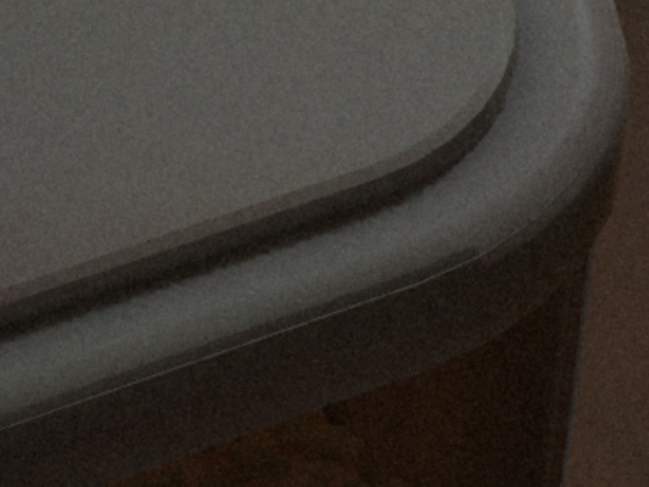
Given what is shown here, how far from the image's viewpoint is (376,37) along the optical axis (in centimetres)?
35.7

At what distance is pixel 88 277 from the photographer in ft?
1.10

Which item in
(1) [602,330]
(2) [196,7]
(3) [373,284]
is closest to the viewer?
(3) [373,284]

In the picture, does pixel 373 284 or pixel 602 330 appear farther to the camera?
pixel 602 330

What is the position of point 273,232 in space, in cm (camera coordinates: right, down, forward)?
(-0.5, -0.1, 34.2)

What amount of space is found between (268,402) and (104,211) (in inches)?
0.97

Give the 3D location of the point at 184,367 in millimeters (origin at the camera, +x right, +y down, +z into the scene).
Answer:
(-13, 12, 333)

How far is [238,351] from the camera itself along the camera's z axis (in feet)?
1.10

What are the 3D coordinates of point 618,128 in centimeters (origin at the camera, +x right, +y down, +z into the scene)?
(3.0, -1.2, 35.8)

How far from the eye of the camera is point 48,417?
0.33 meters

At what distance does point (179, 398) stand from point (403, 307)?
0.079 ft

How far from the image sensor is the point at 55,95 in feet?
1.16

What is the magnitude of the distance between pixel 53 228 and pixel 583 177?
5.4cm

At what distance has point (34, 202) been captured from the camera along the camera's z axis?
0.34 metres

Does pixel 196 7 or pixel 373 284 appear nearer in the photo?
pixel 373 284

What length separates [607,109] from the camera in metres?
0.36

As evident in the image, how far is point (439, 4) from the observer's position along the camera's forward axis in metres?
0.36

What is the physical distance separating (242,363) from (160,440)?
0.036 ft

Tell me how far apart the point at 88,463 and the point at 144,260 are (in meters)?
0.02

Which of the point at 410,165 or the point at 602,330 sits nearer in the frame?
the point at 410,165

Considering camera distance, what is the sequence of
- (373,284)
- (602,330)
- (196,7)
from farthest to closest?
(602,330)
(196,7)
(373,284)

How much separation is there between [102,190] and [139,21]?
24mm

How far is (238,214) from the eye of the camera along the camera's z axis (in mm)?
341
